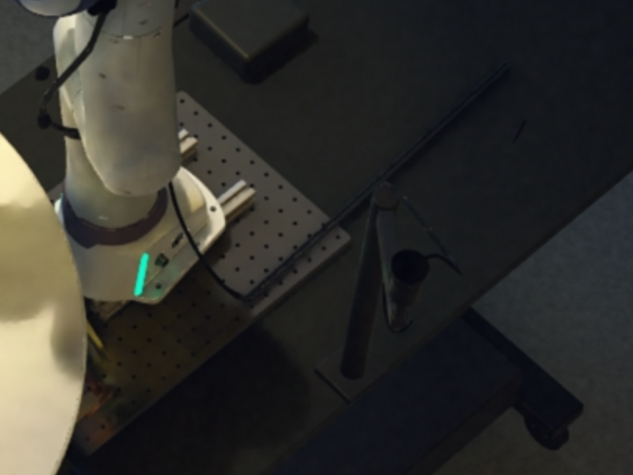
Distance (the spot at (602, 17), the spot at (522, 274)) (m): 0.92
the spot at (183, 327) to the spot at (74, 97) straight line (m): 0.41
depth of the spot at (130, 219) (m): 4.77
